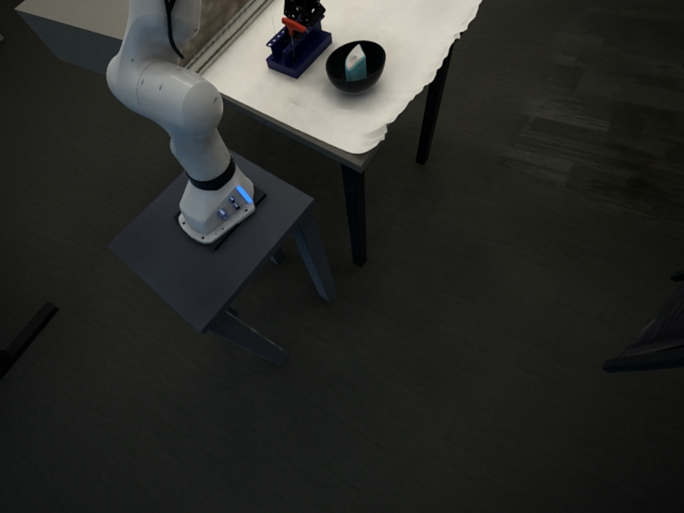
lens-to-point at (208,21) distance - 1.1 m
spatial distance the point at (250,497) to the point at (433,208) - 1.5 m
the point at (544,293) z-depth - 1.5 m
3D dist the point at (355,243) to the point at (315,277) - 0.2 m
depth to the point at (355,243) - 1.4 m
